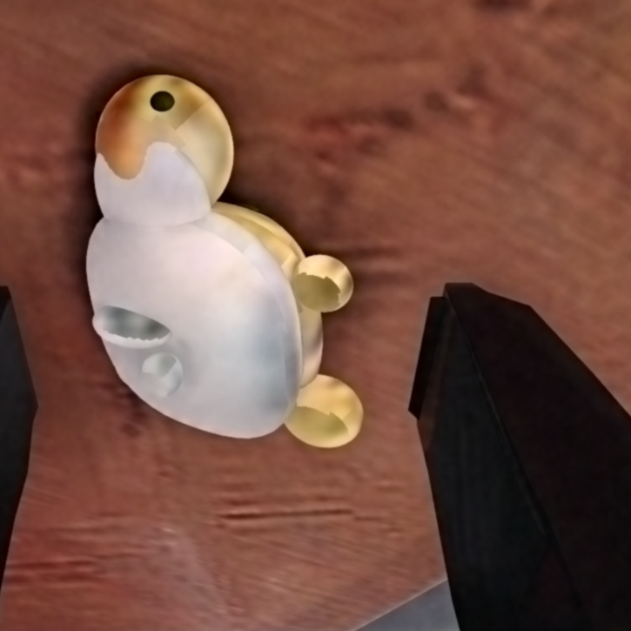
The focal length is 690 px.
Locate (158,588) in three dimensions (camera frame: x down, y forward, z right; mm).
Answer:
(67, 178, -39)

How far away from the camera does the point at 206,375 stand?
3.47 inches

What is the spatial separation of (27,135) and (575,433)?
0.072 meters

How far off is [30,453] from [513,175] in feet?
0.338

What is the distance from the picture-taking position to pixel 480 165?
9.5 centimetres

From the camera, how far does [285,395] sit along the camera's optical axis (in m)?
0.088

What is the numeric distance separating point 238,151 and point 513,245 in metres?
0.044

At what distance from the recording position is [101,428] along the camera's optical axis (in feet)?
0.431

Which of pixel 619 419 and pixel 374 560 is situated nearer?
pixel 619 419

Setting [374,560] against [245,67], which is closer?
[245,67]

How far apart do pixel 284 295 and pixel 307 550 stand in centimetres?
10.4

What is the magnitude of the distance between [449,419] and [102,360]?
0.203ft

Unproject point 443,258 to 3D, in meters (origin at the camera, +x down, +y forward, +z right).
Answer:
(-0.009, 0.107, 0.019)

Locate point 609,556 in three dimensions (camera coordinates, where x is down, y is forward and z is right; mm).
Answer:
(18, 59, 22)

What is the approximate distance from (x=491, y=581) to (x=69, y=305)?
2.82 inches

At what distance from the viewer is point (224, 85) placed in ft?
0.273

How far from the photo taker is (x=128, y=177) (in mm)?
75

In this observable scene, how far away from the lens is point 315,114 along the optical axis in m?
0.087

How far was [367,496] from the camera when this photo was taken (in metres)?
0.153

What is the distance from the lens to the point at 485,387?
73mm
